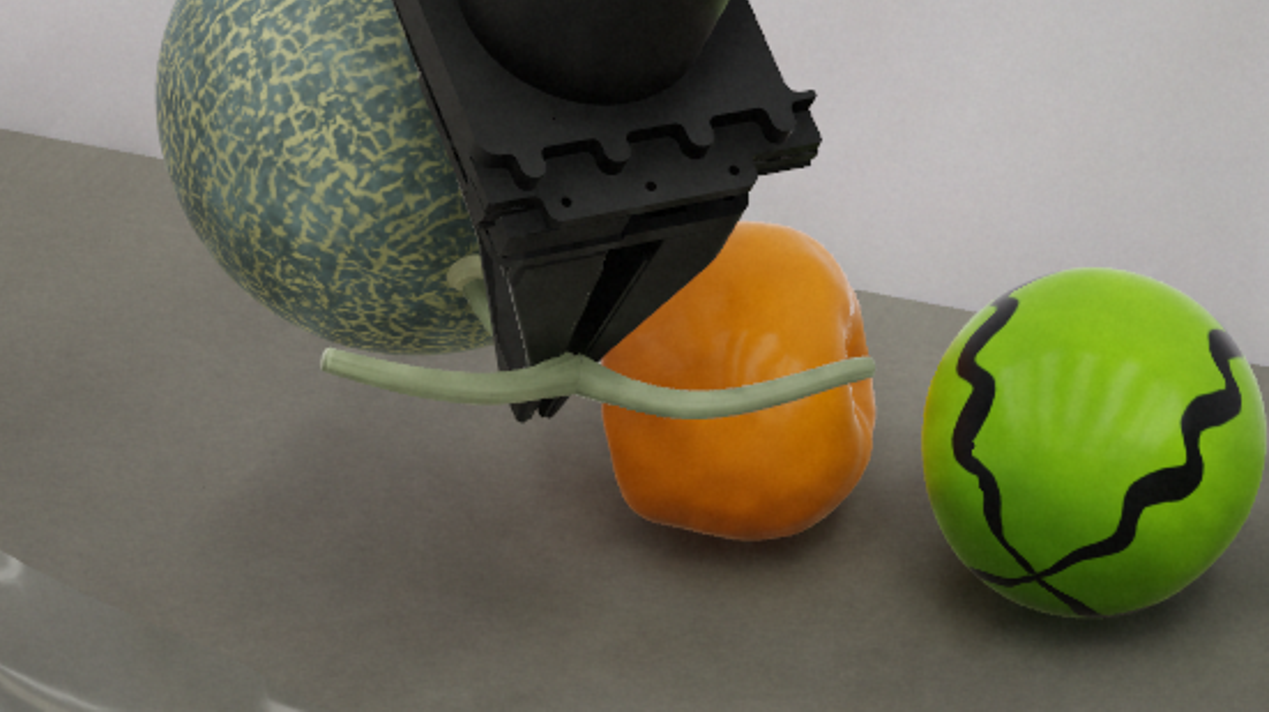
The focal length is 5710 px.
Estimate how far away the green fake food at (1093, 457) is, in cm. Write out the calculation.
Actual size ≈ 8.5 cm
Endpoints: (1093, 267), (1093, 617)
Size in pixels = 617 - 267 = 350 px
Distance = focal length · actual size / size in pixels = 5710 · 8.5 / 350 = 138.7 cm
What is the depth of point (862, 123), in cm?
156.6
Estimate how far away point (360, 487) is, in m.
1.461
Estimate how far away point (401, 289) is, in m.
1.307
